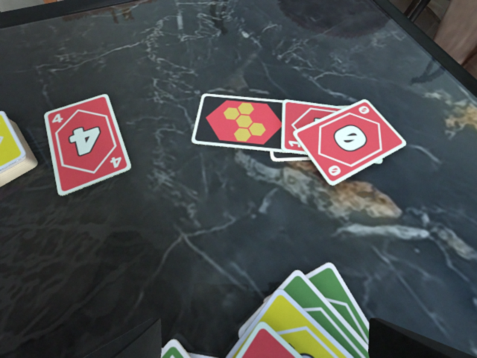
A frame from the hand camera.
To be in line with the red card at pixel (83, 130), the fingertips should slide 0.143 meters to the left.
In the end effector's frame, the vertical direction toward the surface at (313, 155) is up.
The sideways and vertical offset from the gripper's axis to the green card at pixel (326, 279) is 0.050 meters to the right and 0.018 meters down.
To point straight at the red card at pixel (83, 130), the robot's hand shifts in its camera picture up.
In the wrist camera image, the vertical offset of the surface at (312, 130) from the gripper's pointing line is 0.089 meters up.
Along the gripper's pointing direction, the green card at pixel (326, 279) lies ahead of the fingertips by 0.068 meters.
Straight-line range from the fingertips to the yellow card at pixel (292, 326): 0.070 meters.
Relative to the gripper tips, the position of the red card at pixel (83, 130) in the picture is higher.
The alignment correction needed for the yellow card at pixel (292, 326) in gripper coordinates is 0.024 meters to the right and 0.039 meters down.
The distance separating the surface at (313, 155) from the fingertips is 0.134 meters.
